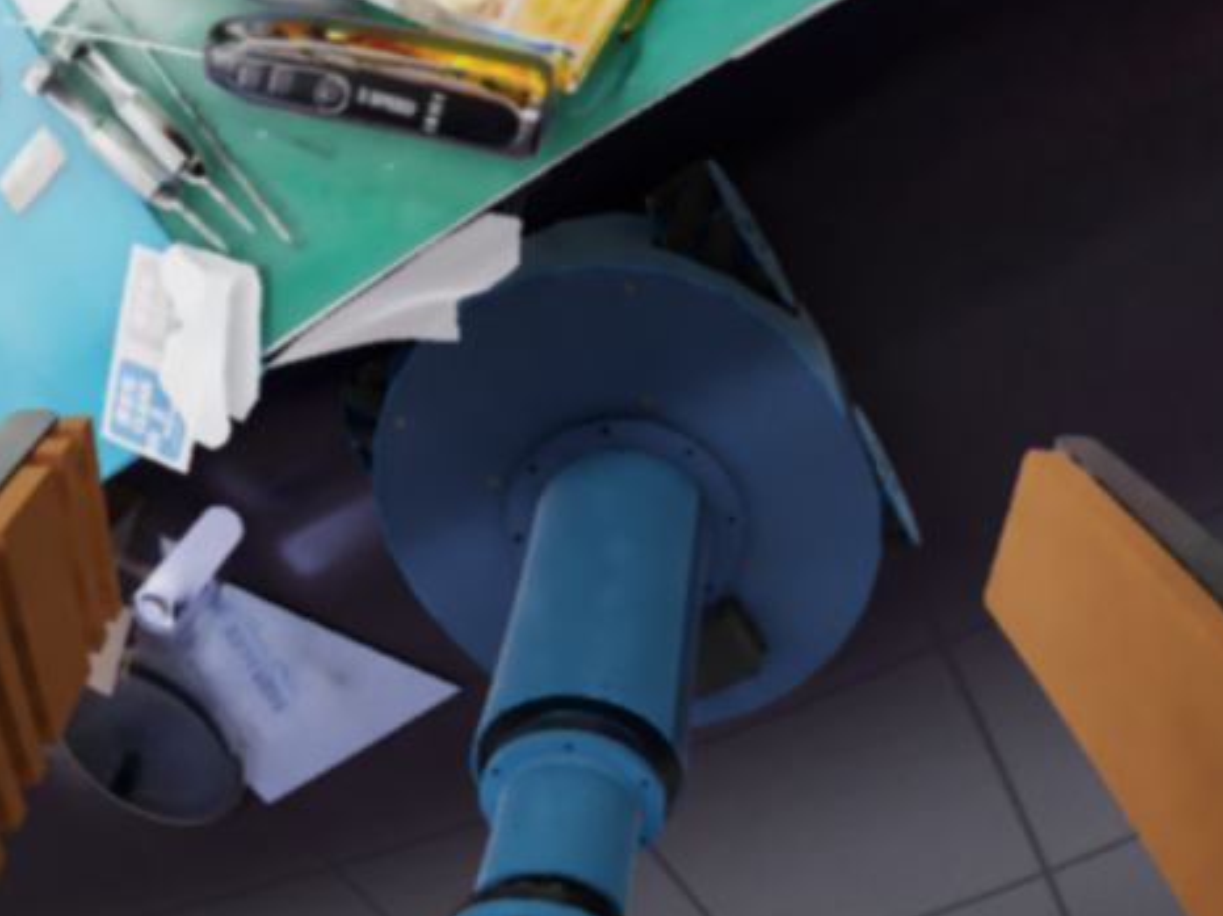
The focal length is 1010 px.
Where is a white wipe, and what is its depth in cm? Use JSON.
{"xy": [216, 366], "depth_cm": 38.6}
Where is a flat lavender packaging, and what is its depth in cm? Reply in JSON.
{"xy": [297, 723], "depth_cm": 166.1}
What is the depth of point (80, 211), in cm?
38.0
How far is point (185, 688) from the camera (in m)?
1.626
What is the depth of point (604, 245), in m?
0.986
